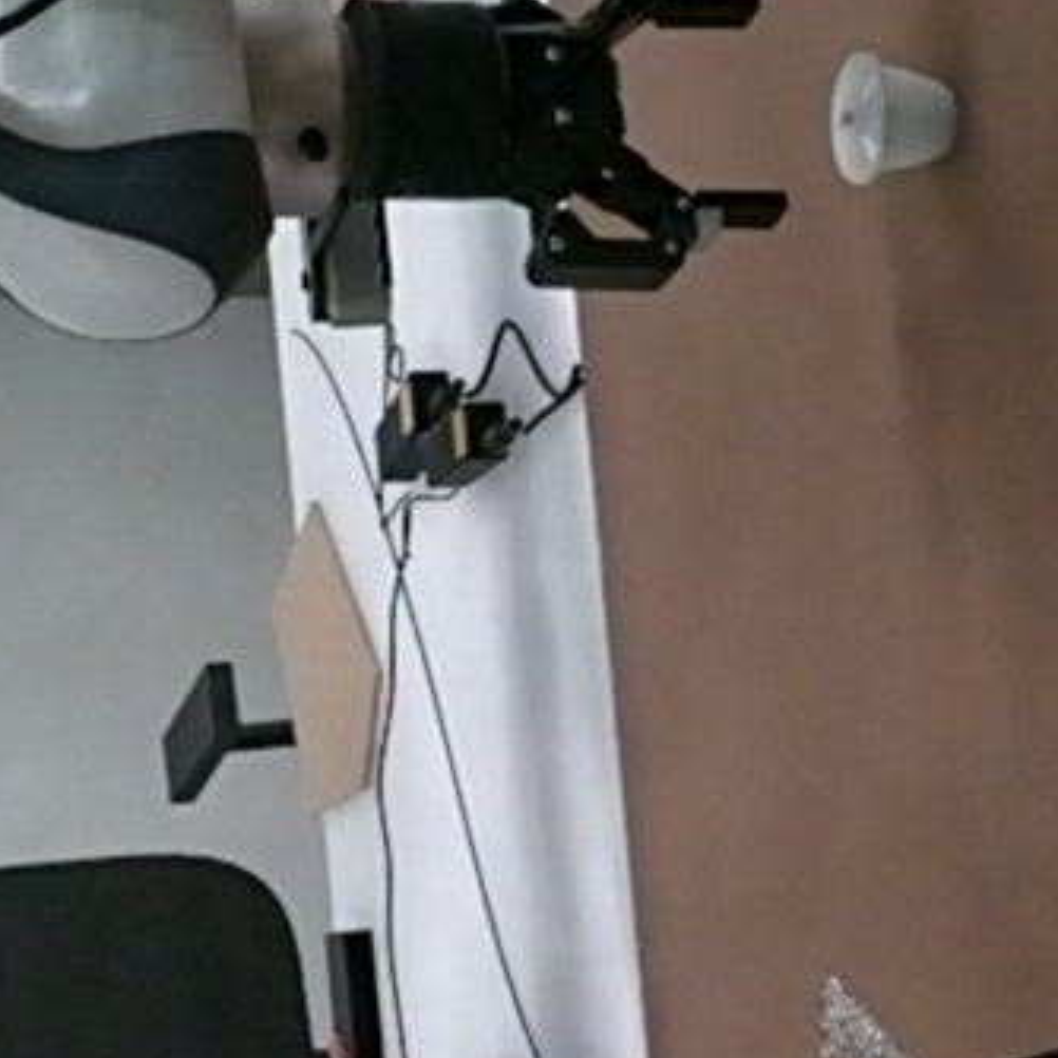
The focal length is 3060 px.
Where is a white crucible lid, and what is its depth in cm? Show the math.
Pixel: (860, 125)
Edge pixels: (861, 53), (861, 183)
Size in pixels = 183 - 53 = 130 px
True size: about 5.1 cm
Distance = focal length * true size / size in pixels = 3060 * 5.1 / 130 = 120.0 cm
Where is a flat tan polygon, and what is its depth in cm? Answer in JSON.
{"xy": [353, 669], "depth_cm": 222.6}
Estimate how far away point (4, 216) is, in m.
0.975
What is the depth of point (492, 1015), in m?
1.989
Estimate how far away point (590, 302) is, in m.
1.686
